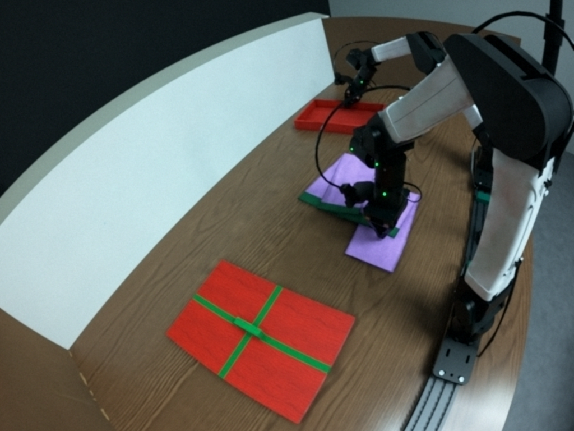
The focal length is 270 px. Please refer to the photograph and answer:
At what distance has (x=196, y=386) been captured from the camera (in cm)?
42.5

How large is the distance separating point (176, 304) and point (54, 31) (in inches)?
47.08

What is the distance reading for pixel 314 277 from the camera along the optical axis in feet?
1.809

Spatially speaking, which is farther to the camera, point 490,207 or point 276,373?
point 276,373

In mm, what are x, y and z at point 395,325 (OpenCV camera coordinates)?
(202, 205, 442)

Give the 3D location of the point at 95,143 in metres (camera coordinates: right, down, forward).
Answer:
(-0.432, -0.161, 0.483)

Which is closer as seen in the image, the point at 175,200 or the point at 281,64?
the point at 175,200

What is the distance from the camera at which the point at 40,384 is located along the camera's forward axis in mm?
277

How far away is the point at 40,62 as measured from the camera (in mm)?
625

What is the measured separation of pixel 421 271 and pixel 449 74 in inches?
16.08

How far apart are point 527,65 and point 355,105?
0.896 meters

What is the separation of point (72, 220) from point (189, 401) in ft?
1.534

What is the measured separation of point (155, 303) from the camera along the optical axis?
0.575 metres

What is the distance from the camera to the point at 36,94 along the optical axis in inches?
26.32

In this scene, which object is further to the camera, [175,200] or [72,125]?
[72,125]

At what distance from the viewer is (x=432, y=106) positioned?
0.861 feet

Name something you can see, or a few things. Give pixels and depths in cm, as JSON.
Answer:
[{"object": "lid", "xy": [229, 322], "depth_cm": 49.2}]

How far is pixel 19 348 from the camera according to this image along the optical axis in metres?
0.302
